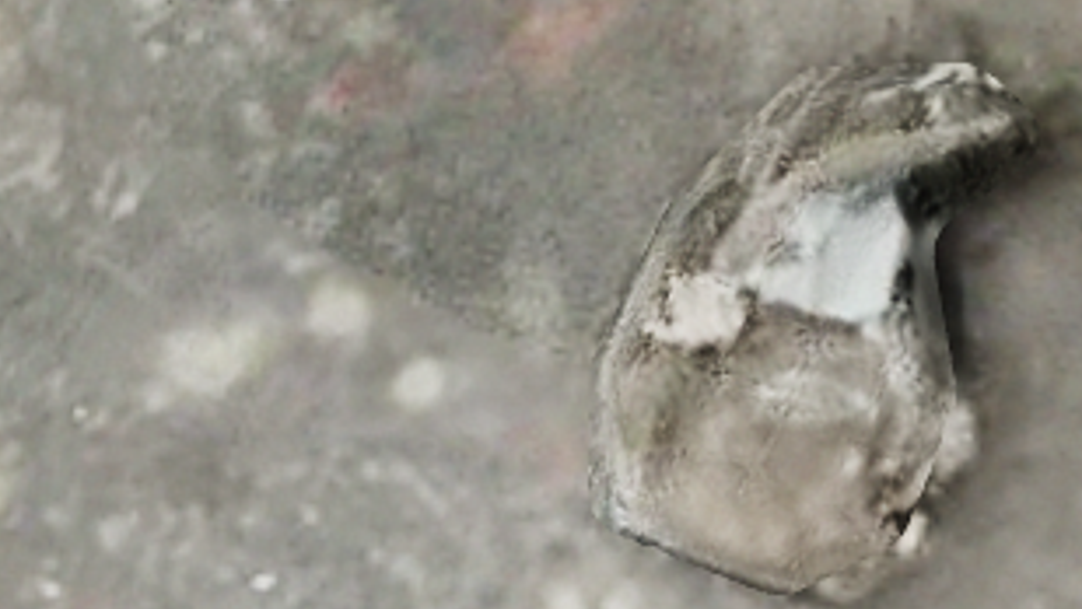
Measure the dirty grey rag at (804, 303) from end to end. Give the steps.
Physical size ≈ 10.6 cm
Endpoints: (700, 566), (900, 66)
Size in the image = √((900 − 700)² + (566 − 66)²) = 539 px
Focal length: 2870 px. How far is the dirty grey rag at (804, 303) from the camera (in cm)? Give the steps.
Depth = focal length × physical size / size in the image = 2870 × 10.6 / 539 = 56.4 cm
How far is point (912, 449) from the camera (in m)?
0.560
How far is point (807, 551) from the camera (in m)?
0.555
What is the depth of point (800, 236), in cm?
56.3
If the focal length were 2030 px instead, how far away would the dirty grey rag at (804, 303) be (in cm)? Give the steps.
Depth = focal length × physical size / size in the image = 2030 × 10.6 / 539 = 39.9 cm
